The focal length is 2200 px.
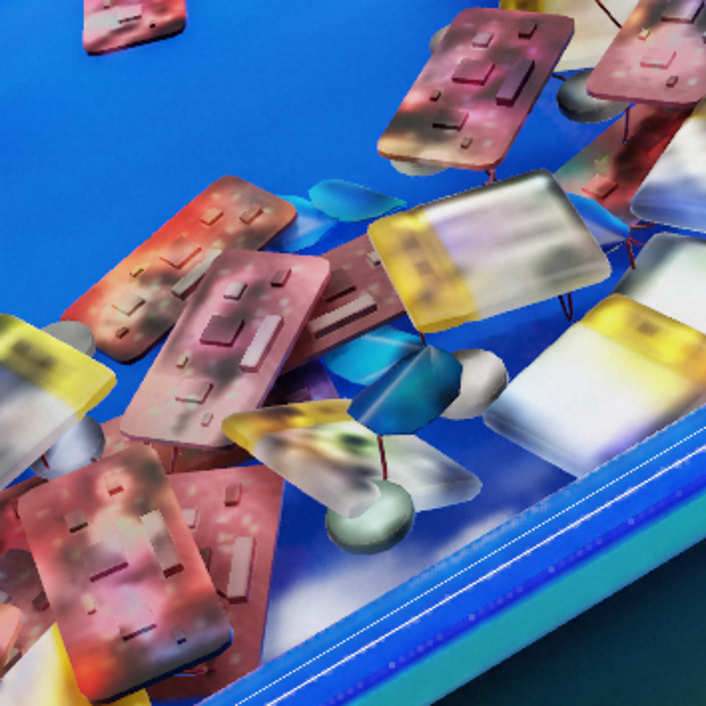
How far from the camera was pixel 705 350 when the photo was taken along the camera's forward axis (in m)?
0.246

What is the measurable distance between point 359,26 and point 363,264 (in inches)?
2.56

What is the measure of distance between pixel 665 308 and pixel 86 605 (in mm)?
77

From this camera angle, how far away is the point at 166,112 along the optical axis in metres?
0.335

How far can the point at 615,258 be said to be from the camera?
28.5 cm

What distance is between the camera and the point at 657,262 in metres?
0.264

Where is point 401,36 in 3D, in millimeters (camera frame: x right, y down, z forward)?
(7, -48, 335)

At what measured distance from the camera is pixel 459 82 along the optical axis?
0.285 meters

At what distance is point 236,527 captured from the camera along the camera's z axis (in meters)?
0.254

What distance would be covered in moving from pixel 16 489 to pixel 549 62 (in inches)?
3.43

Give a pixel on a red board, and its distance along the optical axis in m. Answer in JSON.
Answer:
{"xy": [459, 116], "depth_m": 0.278}

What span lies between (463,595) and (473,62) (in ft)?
0.320

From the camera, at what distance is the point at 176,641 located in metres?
0.226

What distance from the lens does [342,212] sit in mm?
301

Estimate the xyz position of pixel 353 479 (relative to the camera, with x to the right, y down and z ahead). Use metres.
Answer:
(0.000, 0.014, 0.244)
